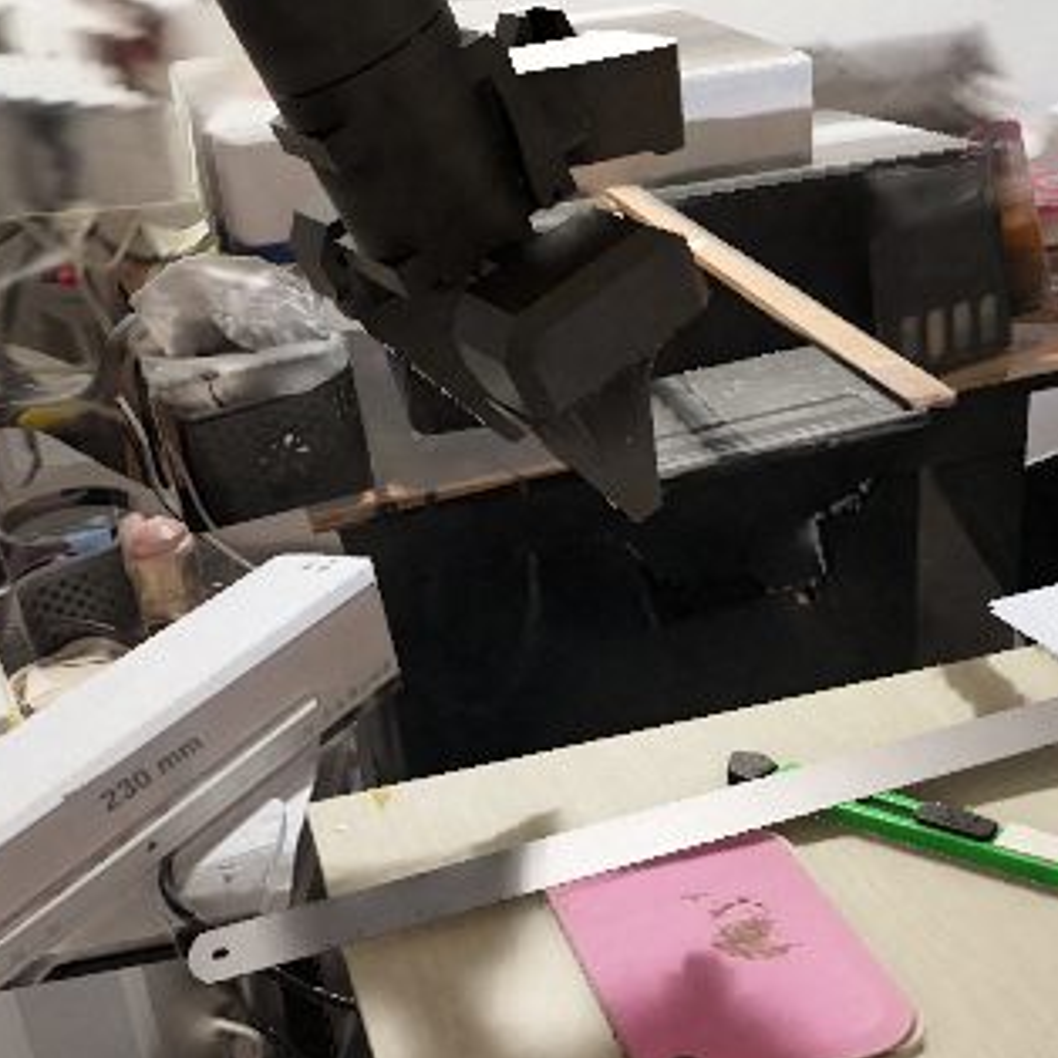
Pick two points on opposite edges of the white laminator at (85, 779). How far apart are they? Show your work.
True size ~ 9.6 cm
Edges: (41, 711), (149, 875)
Size in the image = sqrt((149 - 41)**2 + (875 - 711)**2) = 196 px
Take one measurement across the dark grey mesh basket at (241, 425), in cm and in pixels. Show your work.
True size ~ 12.1 cm
Edges: (161, 446), (358, 397)
Size in the image = sqrt((358 - 161)**2 + (446 - 397)**2) = 203 px
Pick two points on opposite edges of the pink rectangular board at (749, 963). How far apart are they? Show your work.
True size ~ 8.4 cm
Edges: (600, 1010), (857, 930)
Size in the image = sqrt((857 - 600)**2 + (1010 - 930)**2) = 269 px
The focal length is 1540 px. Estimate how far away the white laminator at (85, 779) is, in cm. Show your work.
Distance = focal length * true size / size in the image = 1540 * 9.6 / 196 = 75.4 cm
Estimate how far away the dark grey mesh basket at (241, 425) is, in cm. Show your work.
Distance = focal length * true size / size in the image = 1540 * 12.1 / 203 = 91.8 cm
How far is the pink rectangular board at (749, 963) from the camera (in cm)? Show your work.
Distance = focal length * true size / size in the image = 1540 * 8.4 / 269 = 48.1 cm
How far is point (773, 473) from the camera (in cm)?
118.6
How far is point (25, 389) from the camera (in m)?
1.069
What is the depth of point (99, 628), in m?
0.939
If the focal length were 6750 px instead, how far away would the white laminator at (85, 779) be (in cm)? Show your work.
Distance = focal length * true size / size in the image = 6750 * 9.6 / 196 = 330.6 cm
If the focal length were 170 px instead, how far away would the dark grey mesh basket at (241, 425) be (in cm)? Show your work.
Distance = focal length * true size / size in the image = 170 * 12.1 / 203 = 10.1 cm
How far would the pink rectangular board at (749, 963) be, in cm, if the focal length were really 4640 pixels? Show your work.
Distance = focal length * true size / size in the image = 4640 * 8.4 / 269 = 144.9 cm
